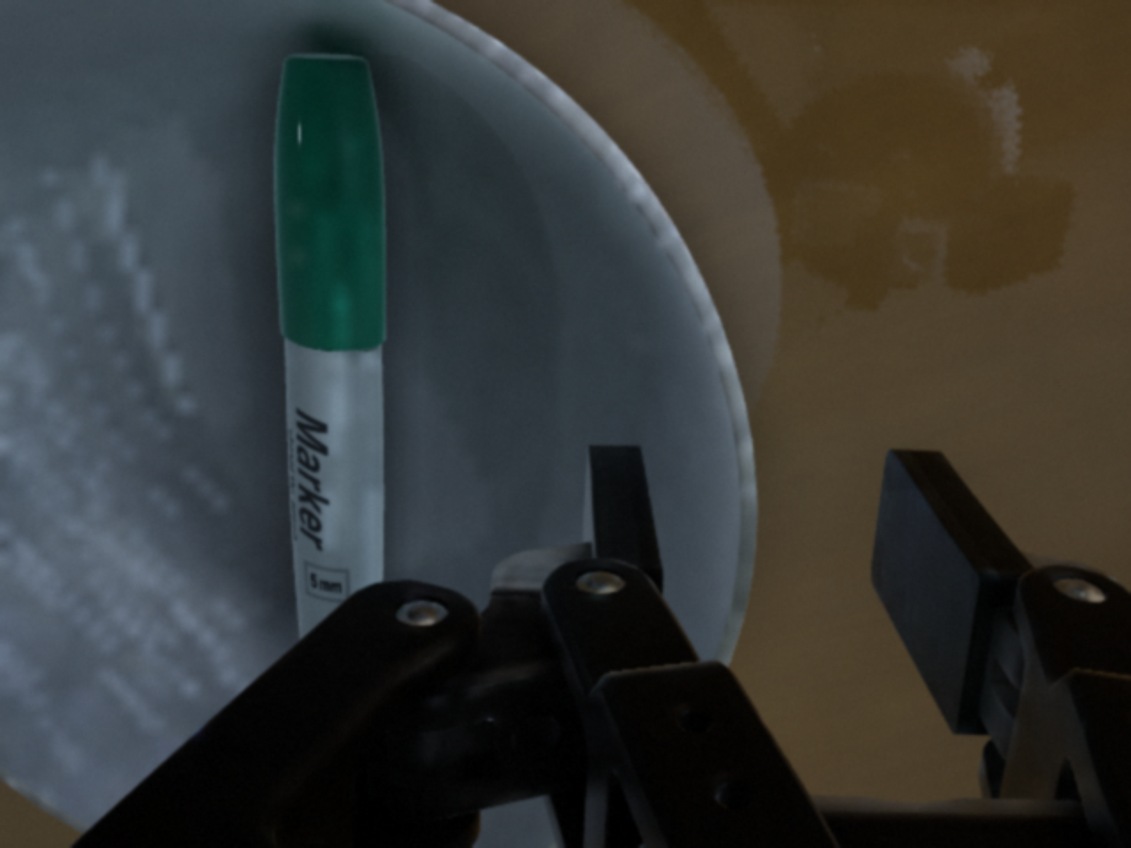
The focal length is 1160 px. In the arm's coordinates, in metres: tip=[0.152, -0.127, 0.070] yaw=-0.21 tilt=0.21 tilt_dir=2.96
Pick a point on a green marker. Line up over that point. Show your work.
Green marker: pixel (352, 507)
Where the gripper would land: (776, 352)
Error right in the picture ≈ -0.080 m
Error up in the picture ≈ -0.029 m
Picture right, in the arm's axes = (cos(yaw), sin(yaw)) = (cos(-0.21), sin(-0.21)) = (0.978, -0.208)
Picture up, in the arm's axes = (-sin(yaw), cos(yaw)) = (0.208, 0.978)
Move = error right · picture right + error up · picture up = -0.080 · (0.978, -0.208) + (-0.029) · (0.208, 0.978) = (-0.084, -0.012) m
Target = tip + move = (0.152, -0.127) + (-0.084, -0.012) = (0.068, -0.139) m
Distance to move = √((-0.084)² + (-0.012)²) = 0.085 m
Lined up before moving (within 0.02 m)? 0.085 ≥ 0.02, so no
